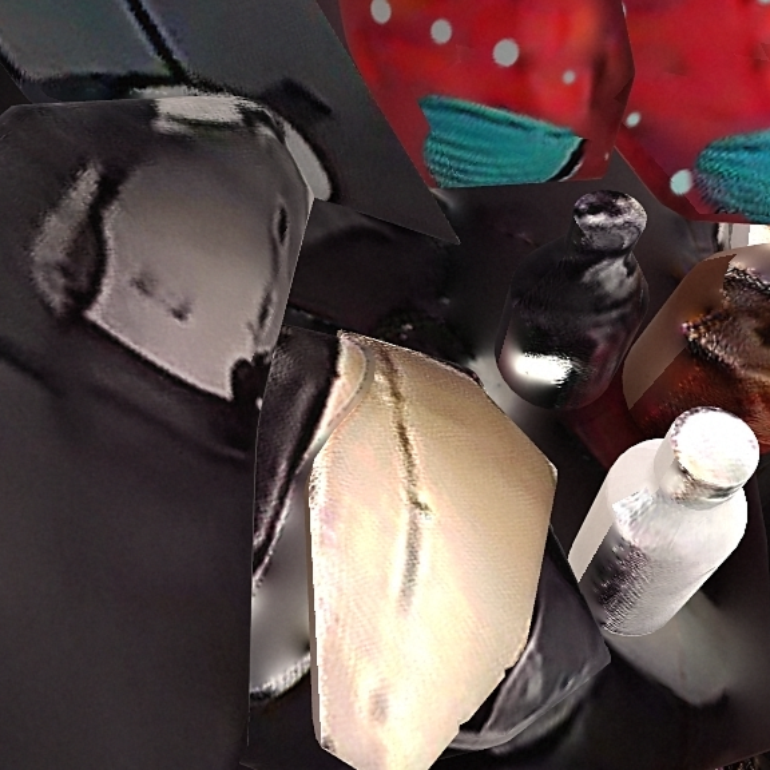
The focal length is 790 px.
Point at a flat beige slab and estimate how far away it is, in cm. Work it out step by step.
Pixel: (384, 548)
Opposite edges: (306, 541), (537, 584)
Apparent size = sqrt((537 - 306)^2 + (584 - 541)^2) = 235 px
Real size: about 6.9 cm
Depth = focal length * real size / apparent size = 790 * 6.9 / 235 = 23.2 cm
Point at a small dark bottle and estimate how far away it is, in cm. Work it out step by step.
Pixel: (570, 312)
Opposite edges: (524, 399), (630, 196)
Apparent size = sqrt((630 - 524)^2 + (399 - 196)^2) = 229 px
Real size: about 9.2 cm
Depth = focal length * real size / apparent size = 790 * 9.2 / 229 = 31.7 cm
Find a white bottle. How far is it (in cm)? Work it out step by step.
Pixel: (659, 570)
Opposite edges: (591, 507), (706, 580)
Apparent size = sqrt((706 - 591)^2 + (580 - 507)^2) = 136 px
Real size: about 4.2 cm
Depth = focal length * real size / apparent size = 790 * 4.2 / 136 = 24.4 cm
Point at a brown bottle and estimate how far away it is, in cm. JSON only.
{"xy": [734, 336], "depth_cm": 27.2}
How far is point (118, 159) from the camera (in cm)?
25.8
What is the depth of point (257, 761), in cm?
23.8
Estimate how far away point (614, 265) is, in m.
0.283
